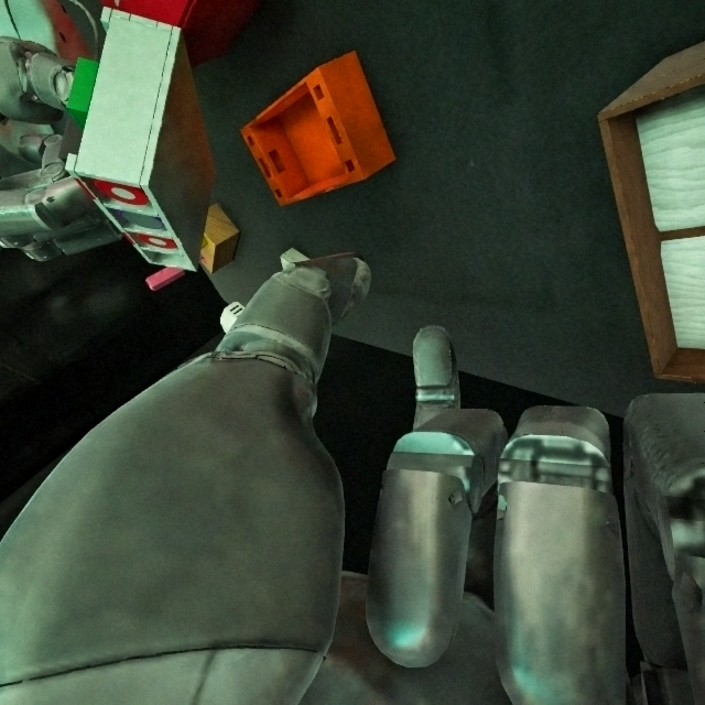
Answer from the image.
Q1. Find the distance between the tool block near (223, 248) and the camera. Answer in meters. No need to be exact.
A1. about 0.61m

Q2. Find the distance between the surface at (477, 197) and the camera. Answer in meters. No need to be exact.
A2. about 0.28m

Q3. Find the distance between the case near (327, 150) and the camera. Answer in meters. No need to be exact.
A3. about 0.35m

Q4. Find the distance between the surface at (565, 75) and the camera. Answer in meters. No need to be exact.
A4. about 0.20m

